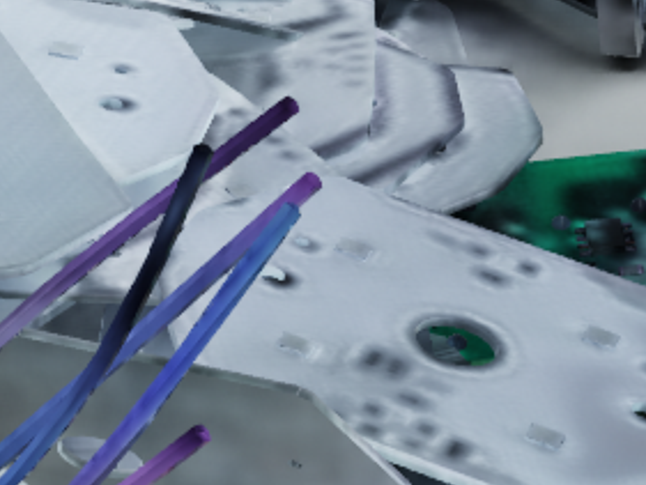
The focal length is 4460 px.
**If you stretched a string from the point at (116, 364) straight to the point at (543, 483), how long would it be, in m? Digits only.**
0.073

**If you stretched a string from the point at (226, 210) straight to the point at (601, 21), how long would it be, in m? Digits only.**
0.118

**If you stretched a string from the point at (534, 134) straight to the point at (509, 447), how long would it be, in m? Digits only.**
0.071

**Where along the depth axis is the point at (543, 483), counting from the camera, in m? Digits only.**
0.429

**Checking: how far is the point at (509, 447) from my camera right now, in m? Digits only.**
0.434

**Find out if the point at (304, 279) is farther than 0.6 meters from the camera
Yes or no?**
no

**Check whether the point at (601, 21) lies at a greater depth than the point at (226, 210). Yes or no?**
yes

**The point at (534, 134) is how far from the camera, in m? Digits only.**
0.497

